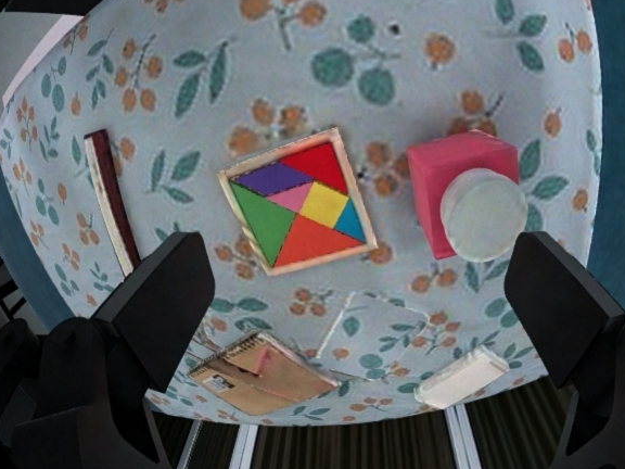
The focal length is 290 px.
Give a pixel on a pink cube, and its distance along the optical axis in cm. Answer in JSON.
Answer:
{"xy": [484, 150], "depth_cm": 16.3}

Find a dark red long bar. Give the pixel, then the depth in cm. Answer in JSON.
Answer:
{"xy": [105, 181], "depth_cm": 26.9}

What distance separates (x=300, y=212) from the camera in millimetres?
262

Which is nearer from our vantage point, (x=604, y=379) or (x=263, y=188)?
(x=604, y=379)

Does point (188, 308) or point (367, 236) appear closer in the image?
point (188, 308)

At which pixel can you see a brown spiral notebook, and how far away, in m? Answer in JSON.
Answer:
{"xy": [246, 375], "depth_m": 0.399}

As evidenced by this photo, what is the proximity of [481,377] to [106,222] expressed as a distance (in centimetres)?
54.5

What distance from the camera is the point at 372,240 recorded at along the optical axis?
0.27 metres

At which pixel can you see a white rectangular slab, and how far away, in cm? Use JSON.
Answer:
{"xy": [455, 381], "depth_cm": 35.4}

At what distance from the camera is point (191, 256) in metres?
0.07

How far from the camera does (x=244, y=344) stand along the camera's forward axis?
36.2cm

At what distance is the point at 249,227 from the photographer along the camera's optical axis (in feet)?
0.91

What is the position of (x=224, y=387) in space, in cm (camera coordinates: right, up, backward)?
(-15.3, -25.3, -43.0)

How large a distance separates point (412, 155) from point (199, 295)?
0.606 ft

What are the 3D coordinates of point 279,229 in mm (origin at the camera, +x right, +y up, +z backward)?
(-31, 4, -274)

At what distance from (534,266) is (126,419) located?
0.316 feet

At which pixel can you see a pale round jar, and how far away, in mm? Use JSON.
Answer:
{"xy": [485, 227], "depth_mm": 149}

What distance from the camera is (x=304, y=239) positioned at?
27.5 centimetres

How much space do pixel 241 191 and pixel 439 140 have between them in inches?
7.06

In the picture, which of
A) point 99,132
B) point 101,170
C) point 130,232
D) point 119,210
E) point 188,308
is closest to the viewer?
point 188,308

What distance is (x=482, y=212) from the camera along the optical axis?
0.476 feet

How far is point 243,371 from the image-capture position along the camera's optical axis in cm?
39.6

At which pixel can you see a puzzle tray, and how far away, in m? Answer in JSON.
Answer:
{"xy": [233, 170], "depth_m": 0.252}
